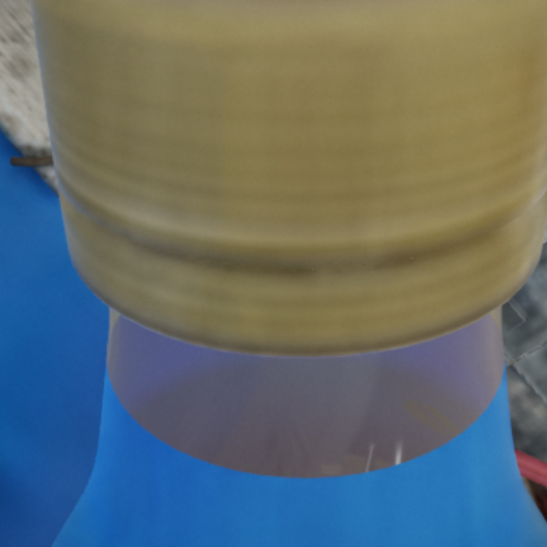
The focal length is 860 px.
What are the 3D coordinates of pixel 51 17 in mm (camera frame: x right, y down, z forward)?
(-10, -12, 40)

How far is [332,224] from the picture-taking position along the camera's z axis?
39 millimetres

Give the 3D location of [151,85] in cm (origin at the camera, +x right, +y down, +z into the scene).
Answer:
(-0.5, -0.8, 3.7)

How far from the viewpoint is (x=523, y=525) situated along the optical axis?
63 mm

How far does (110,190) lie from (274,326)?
10 mm

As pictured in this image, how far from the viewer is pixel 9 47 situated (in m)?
0.376

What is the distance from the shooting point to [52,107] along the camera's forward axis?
0.044m

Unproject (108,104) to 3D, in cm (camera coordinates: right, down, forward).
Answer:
(-0.8, -0.8, 3.9)

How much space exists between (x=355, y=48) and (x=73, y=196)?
0.71 inches

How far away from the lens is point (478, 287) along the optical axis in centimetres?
4.4

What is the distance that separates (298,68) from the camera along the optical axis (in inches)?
1.39

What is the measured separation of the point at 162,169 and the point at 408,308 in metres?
0.014

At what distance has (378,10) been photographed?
3.5 centimetres

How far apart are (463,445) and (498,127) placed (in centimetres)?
2.1

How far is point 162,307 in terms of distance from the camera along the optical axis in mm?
44

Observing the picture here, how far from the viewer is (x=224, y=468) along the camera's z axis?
50 mm
